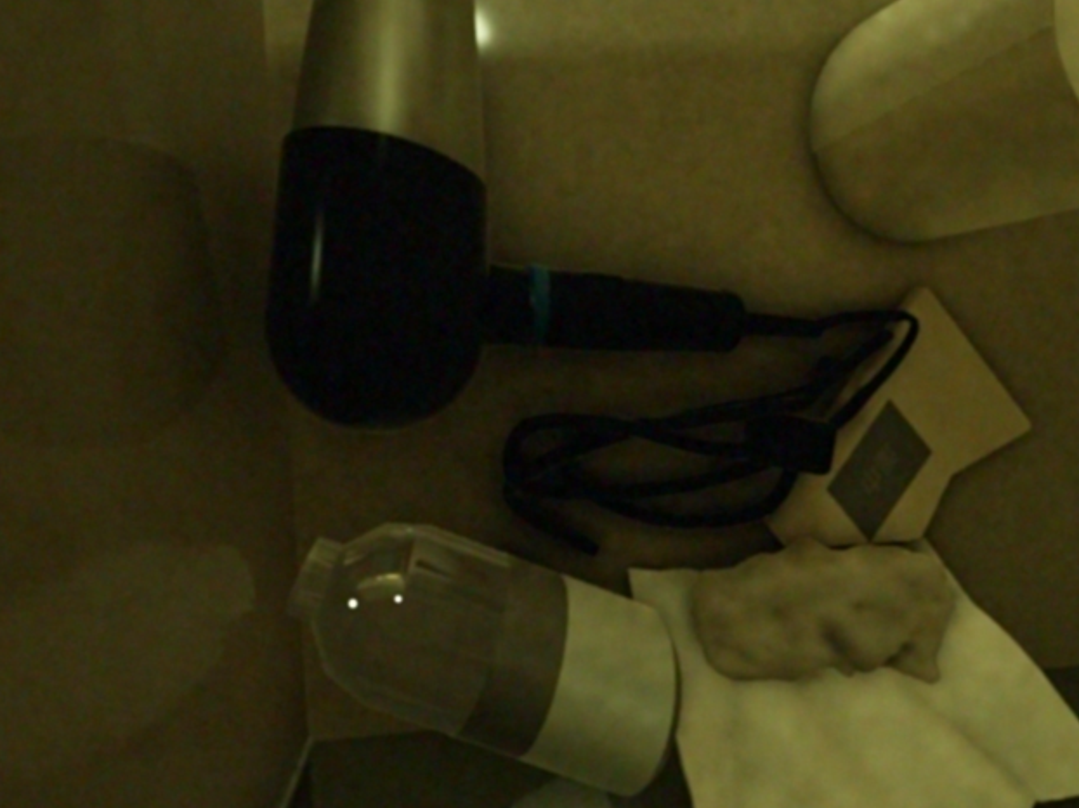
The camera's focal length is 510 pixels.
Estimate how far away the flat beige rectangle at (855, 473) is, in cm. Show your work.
Physical size ≈ 12.6 cm
Edges: (785, 544), (976, 353)
Apparent size = √((976 − 785)² + (544 − 353)²) = 270 px
Distance = focal length × physical size / apparent size = 510 × 12.6 / 270 = 23.8 cm
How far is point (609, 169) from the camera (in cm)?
23.3
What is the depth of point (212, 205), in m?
0.17
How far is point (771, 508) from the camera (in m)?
0.22
